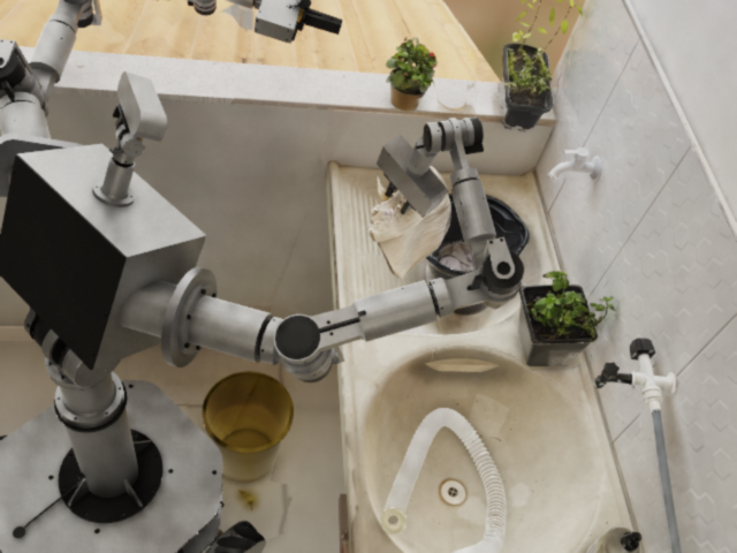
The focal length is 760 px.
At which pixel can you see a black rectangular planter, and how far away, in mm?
(524, 111), 1801 mm

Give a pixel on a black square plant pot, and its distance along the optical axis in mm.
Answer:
(564, 322), 1535 mm

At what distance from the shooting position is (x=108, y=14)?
2.73 m

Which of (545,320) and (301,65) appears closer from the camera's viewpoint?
(545,320)

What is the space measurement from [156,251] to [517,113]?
0.98 meters

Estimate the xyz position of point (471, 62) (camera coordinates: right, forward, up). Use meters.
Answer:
(0.393, 2.900, 0.815)

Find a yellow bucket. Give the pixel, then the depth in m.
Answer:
(253, 437), 2.370 m

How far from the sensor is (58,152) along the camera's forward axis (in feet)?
4.25

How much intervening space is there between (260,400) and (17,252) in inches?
42.53

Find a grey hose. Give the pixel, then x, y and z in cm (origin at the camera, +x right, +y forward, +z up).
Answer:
(671, 525), at (50.2, 125.8, -41.3)

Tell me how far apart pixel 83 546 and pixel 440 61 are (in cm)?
194.3

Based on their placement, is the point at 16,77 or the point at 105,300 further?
the point at 16,77

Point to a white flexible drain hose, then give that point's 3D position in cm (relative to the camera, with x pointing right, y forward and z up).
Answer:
[392, 516], at (4.4, 143.2, -45.2)

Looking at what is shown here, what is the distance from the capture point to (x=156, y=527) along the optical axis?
185.0 centimetres

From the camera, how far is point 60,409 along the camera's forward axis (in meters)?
1.56

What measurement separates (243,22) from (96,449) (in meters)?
1.91

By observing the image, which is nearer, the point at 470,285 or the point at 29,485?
the point at 470,285

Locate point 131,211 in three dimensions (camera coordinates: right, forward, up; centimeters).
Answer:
(-38.8, 124.7, 10.7)

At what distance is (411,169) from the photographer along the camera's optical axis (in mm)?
1387

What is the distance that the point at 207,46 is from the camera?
252.5 centimetres

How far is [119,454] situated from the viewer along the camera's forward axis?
172.4 cm

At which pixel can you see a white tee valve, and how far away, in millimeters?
(654, 383), 1344 millimeters

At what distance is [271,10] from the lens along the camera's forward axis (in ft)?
5.31
